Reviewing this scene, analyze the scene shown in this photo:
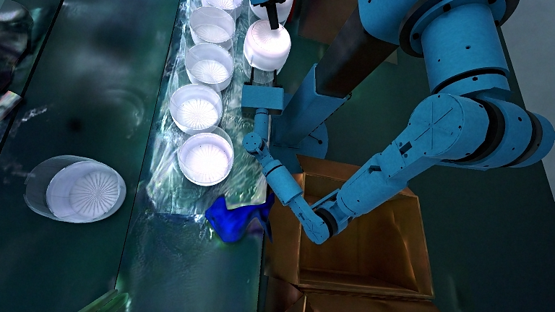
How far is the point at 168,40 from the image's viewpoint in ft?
2.883

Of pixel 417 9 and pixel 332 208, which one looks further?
pixel 332 208

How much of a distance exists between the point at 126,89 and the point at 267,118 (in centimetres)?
48.5

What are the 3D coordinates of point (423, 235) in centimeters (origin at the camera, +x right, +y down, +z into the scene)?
(72.0, 39.3, 114.9)

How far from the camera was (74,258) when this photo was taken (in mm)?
632

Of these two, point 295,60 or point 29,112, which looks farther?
point 295,60

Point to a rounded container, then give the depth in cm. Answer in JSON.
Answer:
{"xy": [89, 190], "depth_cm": 67.8}

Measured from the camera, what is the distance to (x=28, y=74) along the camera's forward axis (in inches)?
28.21

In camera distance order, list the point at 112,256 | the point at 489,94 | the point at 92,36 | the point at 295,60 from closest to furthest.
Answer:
the point at 489,94
the point at 112,256
the point at 92,36
the point at 295,60

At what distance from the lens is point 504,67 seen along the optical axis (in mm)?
344

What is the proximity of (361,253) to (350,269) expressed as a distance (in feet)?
0.423

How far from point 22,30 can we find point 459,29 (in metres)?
1.165

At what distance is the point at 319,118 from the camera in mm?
1041

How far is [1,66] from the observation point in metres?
0.685

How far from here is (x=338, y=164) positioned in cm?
128.4

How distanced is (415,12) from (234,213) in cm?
66.8

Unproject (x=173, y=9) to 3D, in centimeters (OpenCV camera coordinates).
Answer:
(-41.2, -58.0, 92.1)

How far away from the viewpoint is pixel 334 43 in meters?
0.753
